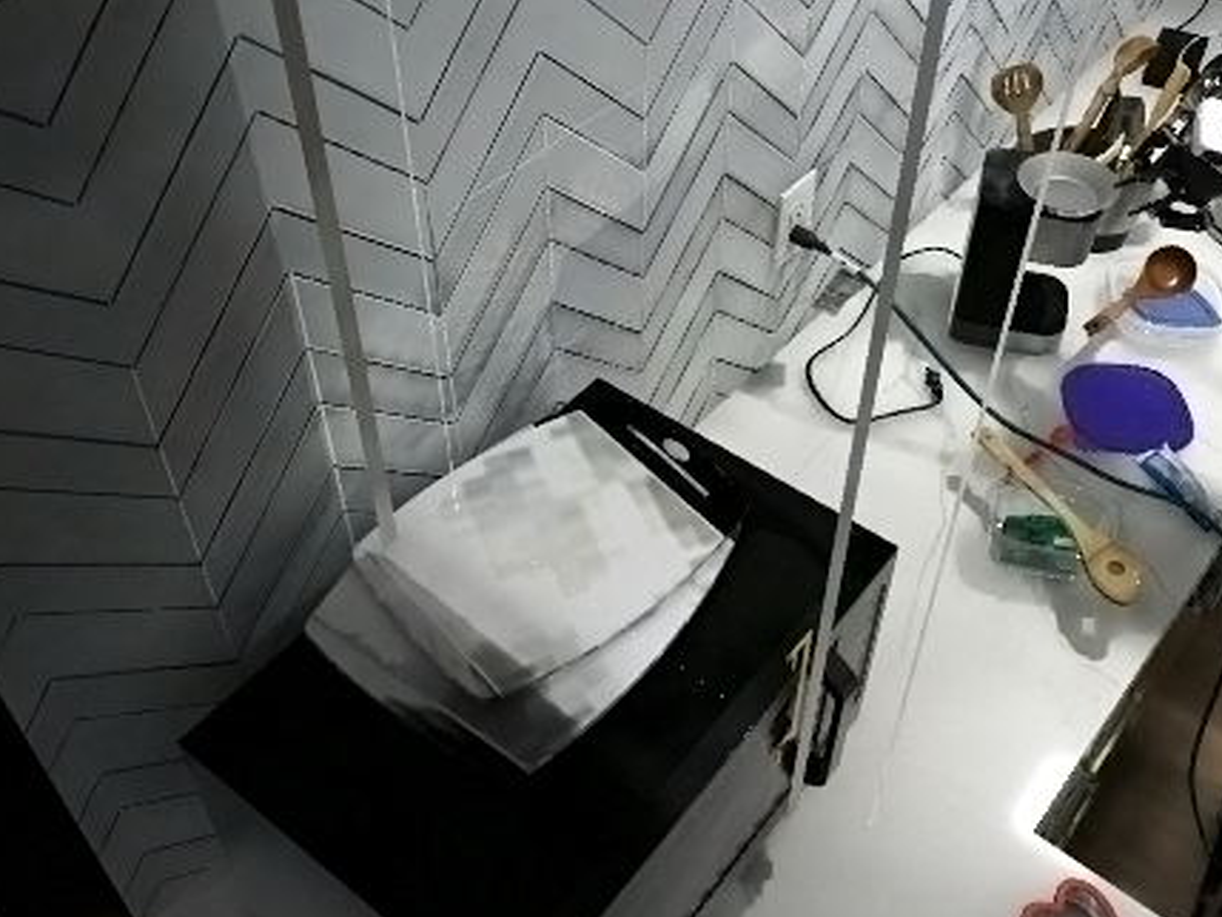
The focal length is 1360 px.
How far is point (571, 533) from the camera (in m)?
1.264
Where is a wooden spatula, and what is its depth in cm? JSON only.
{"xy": [1129, 565], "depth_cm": 159.2}
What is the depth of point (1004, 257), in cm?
184.6
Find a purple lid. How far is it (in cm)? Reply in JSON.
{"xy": [1092, 391], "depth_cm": 190.2}
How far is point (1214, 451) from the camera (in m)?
1.831
